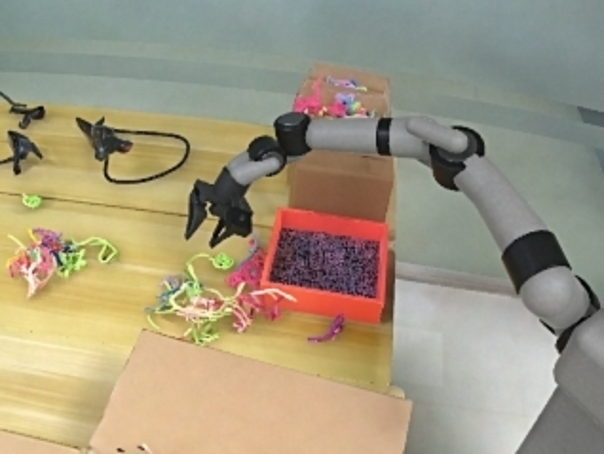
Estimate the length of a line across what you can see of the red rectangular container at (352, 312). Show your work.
Real size ~ 23.3 cm
Edge pixels: (266, 255), (385, 274)
Size in pixels = sqrt((385 - 266)**2 + (274 - 255)**2) = 121 px
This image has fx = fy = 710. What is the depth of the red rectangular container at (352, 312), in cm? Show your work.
Distance = focal length * real size / size in pixels = 710 * 23.3 / 121 = 136.7 cm
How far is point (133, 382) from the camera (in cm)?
97.1
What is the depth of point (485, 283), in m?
2.429
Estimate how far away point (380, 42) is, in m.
1.847
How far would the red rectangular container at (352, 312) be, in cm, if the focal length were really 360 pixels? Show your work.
Distance = focal length * real size / size in pixels = 360 * 23.3 / 121 = 69.3 cm
